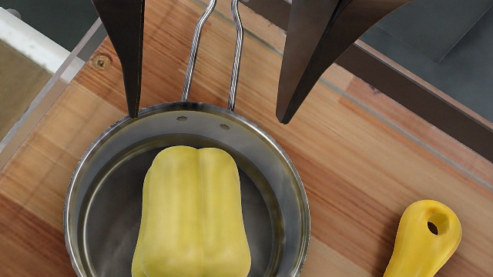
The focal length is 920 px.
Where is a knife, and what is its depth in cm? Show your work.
Position in the image: (413, 242)
Endpoints: (396, 234), (454, 252)
Size in pixels = √((454 − 396)² + (252 − 234)²) = 61 px
Real size ≈ 2.6 cm
Depth = focal length × real size ÷ size in pixels = 920 × 2.6 ÷ 61 = 39.2 cm
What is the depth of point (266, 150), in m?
0.393
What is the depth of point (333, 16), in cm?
29.4
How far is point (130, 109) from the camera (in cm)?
33.7
